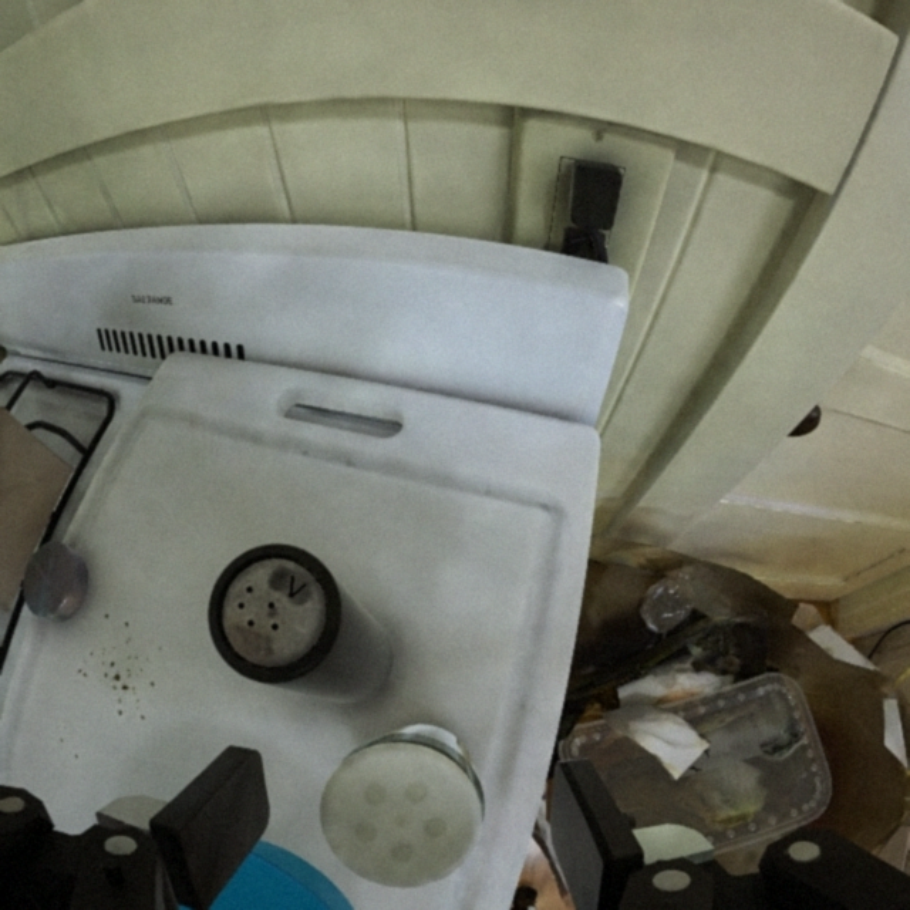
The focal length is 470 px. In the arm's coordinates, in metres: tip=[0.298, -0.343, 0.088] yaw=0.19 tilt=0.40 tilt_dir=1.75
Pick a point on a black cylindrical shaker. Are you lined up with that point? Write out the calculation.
Black cylindrical shaker: pixel (273, 609)
Where the gripper would land: (409, 783)
Gap right in the picture ≈ -0.036 m
Gap up in the picture ≈ 0.042 m
Picture right, in the arm's axes = (cos(yaw), sin(yaw)) = (cos(0.19), sin(0.19)) = (0.982, 0.189)
Picture up, in the arm's axes = (-sin(yaw), cos(yaw)) = (-0.189, 0.982)
Move = gap right * picture right + gap up * picture up = -0.036 * (0.982, 0.189) + 0.042 * (-0.189, 0.982) = (-0.043, 0.034) m
Target = tip + move = (0.298, -0.343) + (-0.043, 0.034) = (0.255, -0.309) m
Length of the move = sqrt((-0.043)^2 + 0.034^2) = 0.055 m
Lined up (within 0.02 m)? 0.055 >= 0.02, so no
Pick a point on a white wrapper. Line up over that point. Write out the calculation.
White wrapper: pixel (670, 730)
Where the gripper would land: (409, 783)
Gap right in the picture ≈ 0.189 m
Gap up in the picture ≈ -0.014 m (measured parallel to the ground, though from here the point appears above the landing spot)
Picture right, in the arm's axes = (cos(yaw), sin(yaw)) = (cos(0.19), sin(0.19)) = (0.982, 0.189)
Picture up, in the arm's axes = (-sin(yaw), cos(yaw)) = (-0.189, 0.982)
Move = gap right * picture right + gap up * picture up = 0.189 * (0.982, 0.189) + (-0.014) * (-0.189, 0.982) = (0.188, 0.022) m
Target = tip + move = (0.298, -0.343) + (0.188, 0.022) = (0.486, -0.321) m
Length of the move = sqrt(0.188^2 + 0.022^2) = 0.189 m
Lined up before the move (within 0.02 m)? 0.189 >= 0.02, so no
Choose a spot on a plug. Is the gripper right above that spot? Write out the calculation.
Plug: pixel (587, 208)
Where the gripper would land: (409, 783)
Gap right in the picture ≈ 0.077 m
Gap up in the picture ≈ 0.230 m
Picture right, in the arm's axes = (cos(yaw), sin(yaw)) = (cos(0.19), sin(0.19)) = (0.982, 0.189)
Picture up, in the arm's axes = (-sin(yaw), cos(yaw)) = (-0.189, 0.982)
Move = gap right * picture right + gap up * picture up = 0.077 * (0.982, 0.189) + 0.230 * (-0.189, 0.982) = (0.032, 0.240) m
Target = tip + move = (0.298, -0.343) + (0.032, 0.240) = (0.330, -0.103) m
Length of the move = sqrt(0.032^2 + 0.240^2) = 0.242 m
Lined up (within 0.02 m)? 0.242 >= 0.02, so no
